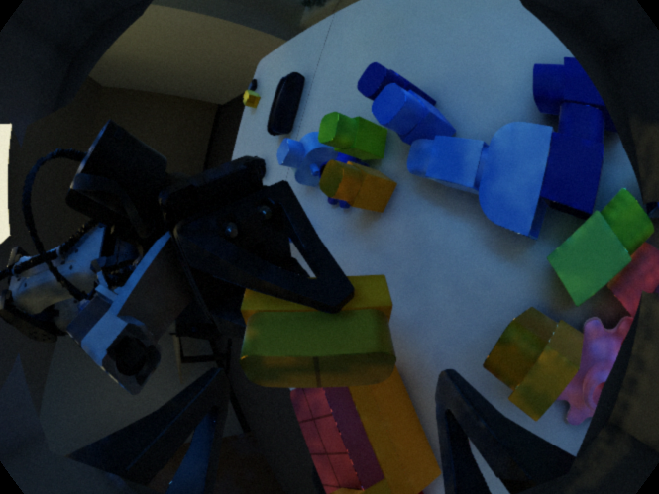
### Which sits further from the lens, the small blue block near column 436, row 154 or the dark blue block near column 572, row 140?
the small blue block

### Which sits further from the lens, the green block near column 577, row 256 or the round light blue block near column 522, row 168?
the round light blue block

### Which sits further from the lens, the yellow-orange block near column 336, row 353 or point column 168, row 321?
point column 168, row 321

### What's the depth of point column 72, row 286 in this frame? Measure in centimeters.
12.4 cm

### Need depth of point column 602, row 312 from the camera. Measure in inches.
3.7 in

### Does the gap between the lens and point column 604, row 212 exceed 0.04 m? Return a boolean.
true

